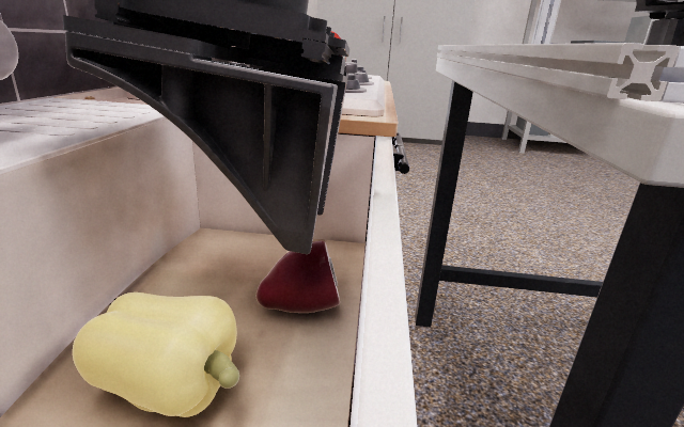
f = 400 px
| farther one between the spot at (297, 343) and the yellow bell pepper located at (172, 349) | spot at (297, 343) |
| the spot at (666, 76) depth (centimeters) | 15.3 |
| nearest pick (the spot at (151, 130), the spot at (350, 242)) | spot at (151, 130) |
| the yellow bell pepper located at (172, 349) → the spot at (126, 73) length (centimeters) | 11.0 |
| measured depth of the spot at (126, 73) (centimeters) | 15.8 |
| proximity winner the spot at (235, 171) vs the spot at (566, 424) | spot at (235, 171) |
